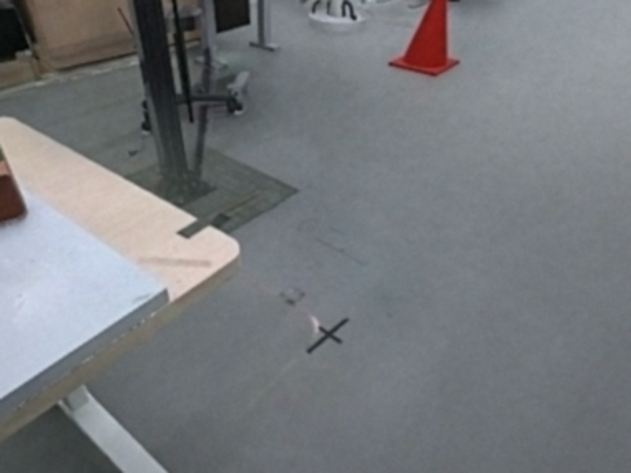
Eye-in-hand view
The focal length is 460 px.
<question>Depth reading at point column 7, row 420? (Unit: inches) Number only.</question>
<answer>14.1</answer>
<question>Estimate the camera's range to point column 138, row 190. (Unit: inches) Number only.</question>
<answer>25.2</answer>
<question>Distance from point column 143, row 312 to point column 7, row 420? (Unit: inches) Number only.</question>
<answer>5.6</answer>
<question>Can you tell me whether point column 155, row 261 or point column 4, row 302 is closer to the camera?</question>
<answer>point column 4, row 302</answer>
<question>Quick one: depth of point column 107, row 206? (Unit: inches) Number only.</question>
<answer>23.8</answer>
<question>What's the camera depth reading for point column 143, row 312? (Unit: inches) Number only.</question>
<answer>17.5</answer>
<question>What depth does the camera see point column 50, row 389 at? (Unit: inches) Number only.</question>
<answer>15.1</answer>
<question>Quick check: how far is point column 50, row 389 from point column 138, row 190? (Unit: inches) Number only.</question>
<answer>12.7</answer>
